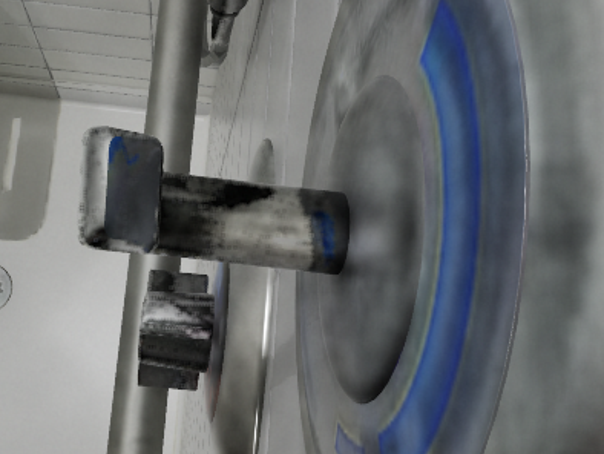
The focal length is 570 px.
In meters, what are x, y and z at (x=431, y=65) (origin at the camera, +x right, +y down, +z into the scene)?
(0.014, -0.019, 0.072)

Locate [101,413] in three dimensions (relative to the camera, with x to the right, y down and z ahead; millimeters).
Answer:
(-426, 399, 1127)

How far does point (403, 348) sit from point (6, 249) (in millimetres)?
1291

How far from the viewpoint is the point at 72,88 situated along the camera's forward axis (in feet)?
4.067

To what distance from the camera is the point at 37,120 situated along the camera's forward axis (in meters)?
1.266

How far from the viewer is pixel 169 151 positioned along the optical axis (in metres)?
0.405

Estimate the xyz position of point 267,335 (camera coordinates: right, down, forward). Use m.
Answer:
(-0.015, 0.046, 0.239)

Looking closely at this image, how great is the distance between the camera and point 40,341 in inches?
44.75

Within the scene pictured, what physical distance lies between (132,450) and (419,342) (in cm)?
32.9

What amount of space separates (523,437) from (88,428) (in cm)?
123.2

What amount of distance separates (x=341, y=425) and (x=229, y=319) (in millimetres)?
157

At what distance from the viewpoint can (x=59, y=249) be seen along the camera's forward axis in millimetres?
1200

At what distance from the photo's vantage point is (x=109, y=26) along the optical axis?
3.383 feet

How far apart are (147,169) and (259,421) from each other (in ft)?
0.610

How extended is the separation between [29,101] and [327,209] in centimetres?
138.6

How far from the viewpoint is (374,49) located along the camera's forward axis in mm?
94

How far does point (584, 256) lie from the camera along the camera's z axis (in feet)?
0.145

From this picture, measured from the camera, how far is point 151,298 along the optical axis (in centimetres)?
27.3
